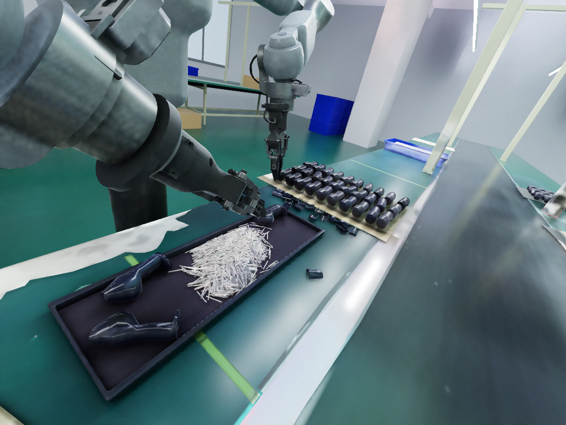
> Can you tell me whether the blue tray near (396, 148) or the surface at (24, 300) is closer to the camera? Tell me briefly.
The surface at (24, 300) is nearer.
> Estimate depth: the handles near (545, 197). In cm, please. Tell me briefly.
The camera is 130.9 centimetres from the handles near (545, 197).
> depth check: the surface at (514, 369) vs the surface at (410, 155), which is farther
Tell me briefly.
The surface at (410, 155) is the farther one.
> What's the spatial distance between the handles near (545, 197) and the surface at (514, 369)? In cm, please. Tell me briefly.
My estimate is 149.8 centimetres.
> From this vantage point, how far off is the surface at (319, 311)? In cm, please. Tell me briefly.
Roughly 37.2 centimetres.
